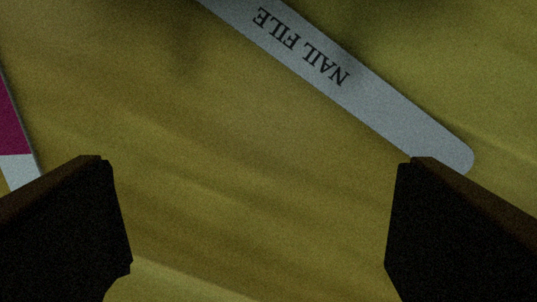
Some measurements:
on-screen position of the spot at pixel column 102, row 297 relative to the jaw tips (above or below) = below
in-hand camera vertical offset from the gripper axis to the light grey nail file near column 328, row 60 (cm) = up by 3
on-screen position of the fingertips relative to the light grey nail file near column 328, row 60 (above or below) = below
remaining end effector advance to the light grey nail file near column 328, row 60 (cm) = 7
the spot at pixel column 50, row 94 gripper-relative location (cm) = left by 10, up by 1, forward by 8
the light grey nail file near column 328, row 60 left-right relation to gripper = right
